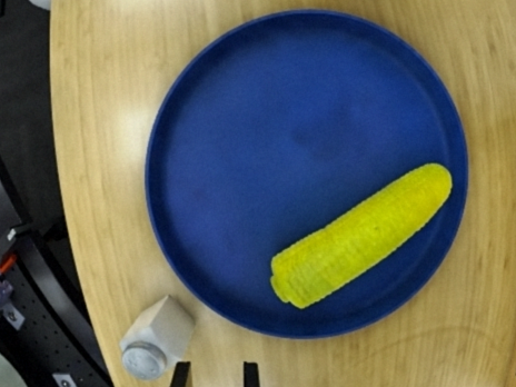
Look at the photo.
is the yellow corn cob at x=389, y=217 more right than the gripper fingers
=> yes
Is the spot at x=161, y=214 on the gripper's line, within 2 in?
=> no
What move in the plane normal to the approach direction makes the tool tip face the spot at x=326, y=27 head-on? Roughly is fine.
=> right by 3 in / up by 8 in
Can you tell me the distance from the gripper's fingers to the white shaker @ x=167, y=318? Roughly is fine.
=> 4 in
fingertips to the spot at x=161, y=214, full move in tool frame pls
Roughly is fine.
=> left by 2 in / up by 3 in / forward by 4 in
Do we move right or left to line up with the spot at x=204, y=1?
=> left
